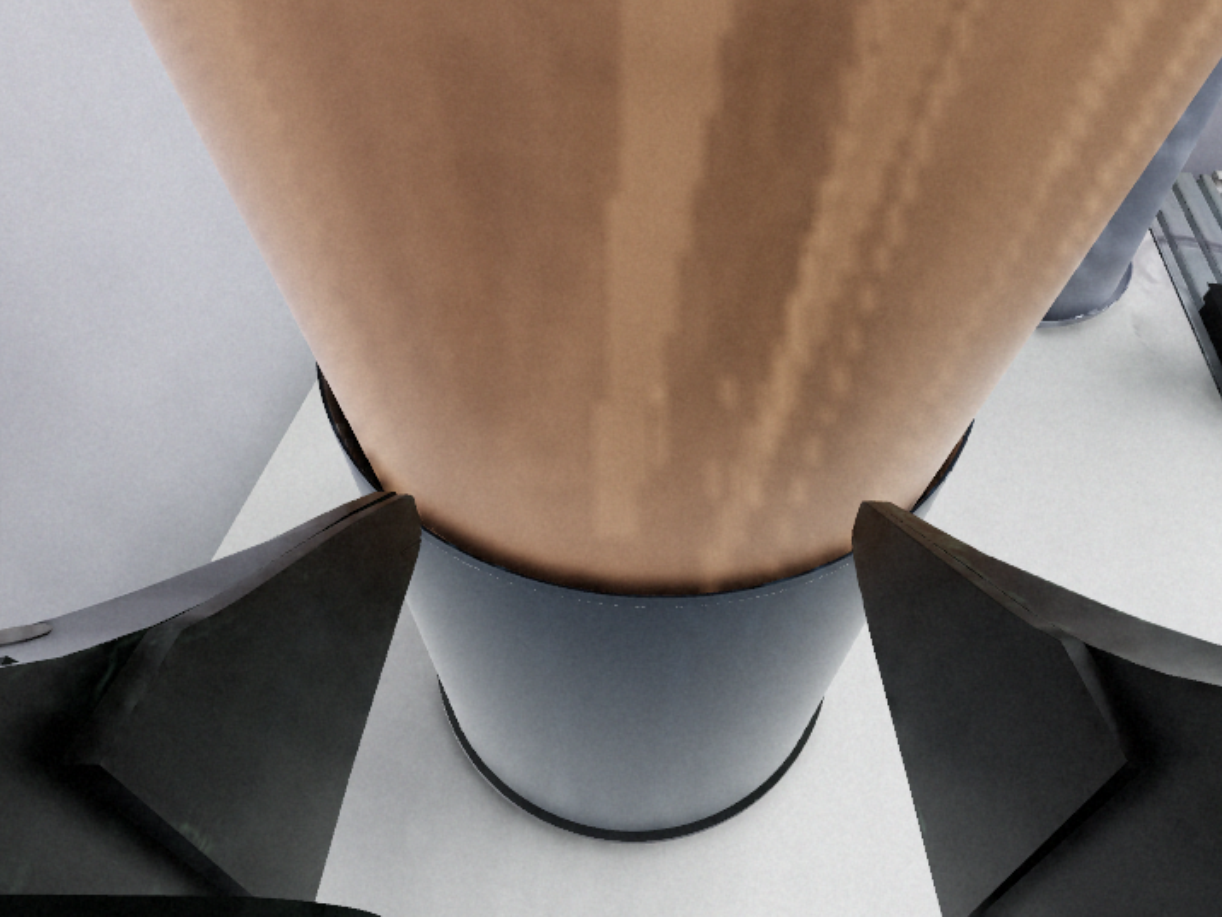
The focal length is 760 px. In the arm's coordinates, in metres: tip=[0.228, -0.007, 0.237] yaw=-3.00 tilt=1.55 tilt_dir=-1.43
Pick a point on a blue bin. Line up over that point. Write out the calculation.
Blue bin: pixel (680, 747)
Spot straight below the gripper: (619, 831)
Gap right in the picture ≈ 0.022 m
Gap up in the picture ≈ 0.005 m
Picture right, in the arm's axes = (cos(yaw), sin(yaw)) = (cos(-3.00), sin(-3.00)) = (-0.990, -0.141)
Picture up, in the arm's axes = (-sin(yaw), cos(yaw)) = (0.141, -0.990)
Move = gap right × picture right + gap up × picture up = 0.022 × (-0.990, -0.141) + 0.005 × (0.141, -0.990) = (-0.021, -0.008) m
Goal = tip + move = (0.228, -0.007) + (-0.021, -0.008) = (0.207, -0.015) m
Length of the move = √((-0.021)² + (-0.008)²) = 0.022 m
Lined up before the move (within 0.02 m)? 0.022 ≥ 0.02, so no
